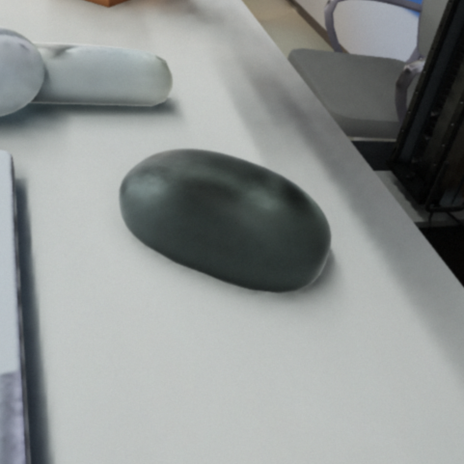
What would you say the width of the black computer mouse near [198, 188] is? 55mm.
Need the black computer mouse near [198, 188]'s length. 98mm.
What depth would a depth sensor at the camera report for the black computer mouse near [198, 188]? 203mm.
